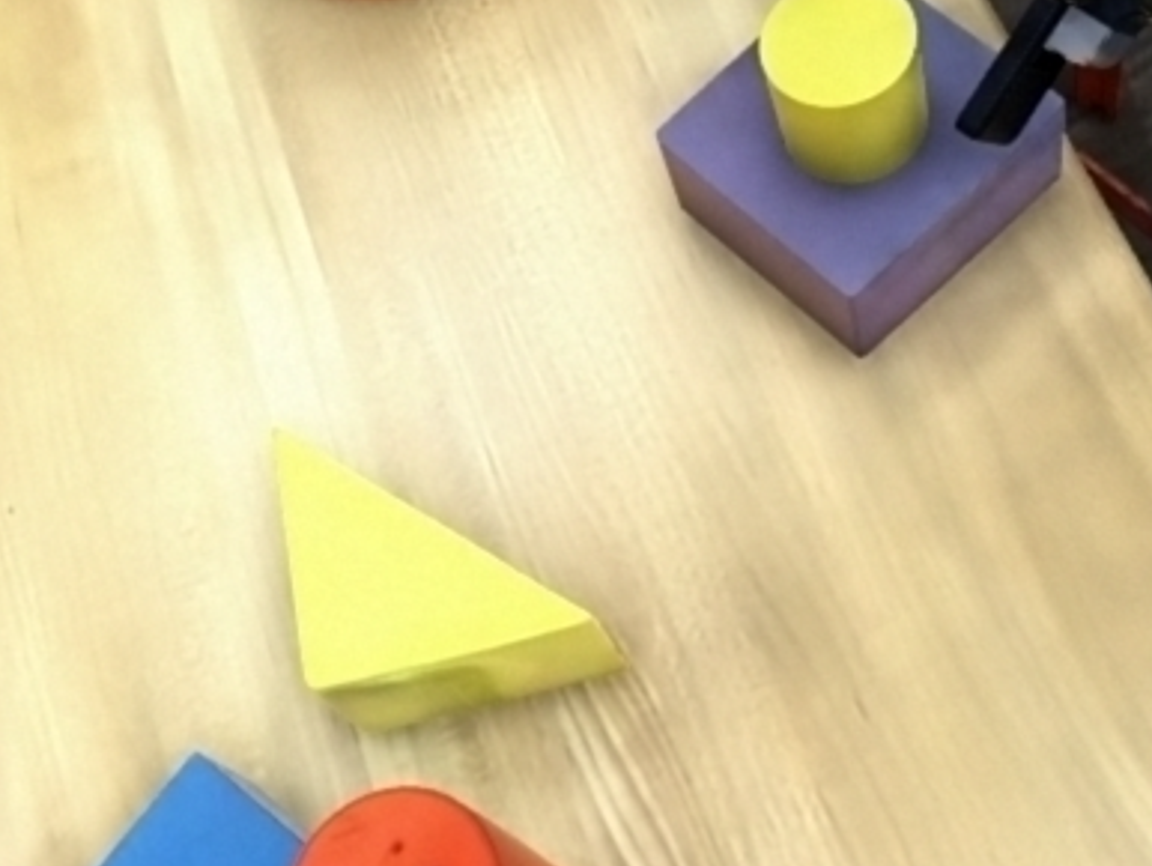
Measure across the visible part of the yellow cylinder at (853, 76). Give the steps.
Actual size ≈ 3.7 cm
Edges: (770, 89), (922, 67)
Apparent size = sqrt((922 - 770)^2 + (89 - 67)^2) = 154 px
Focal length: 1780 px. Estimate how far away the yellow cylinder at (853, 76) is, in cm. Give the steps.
Depth = focal length * actual size / apparent size = 1780 * 3.7 / 154 = 42.8 cm
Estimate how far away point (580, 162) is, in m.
0.523
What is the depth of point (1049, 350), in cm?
46.6
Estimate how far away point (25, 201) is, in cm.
56.4
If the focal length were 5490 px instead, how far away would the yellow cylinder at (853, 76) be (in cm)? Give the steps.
Depth = focal length * actual size / apparent size = 5490 * 3.7 / 154 = 131.9 cm
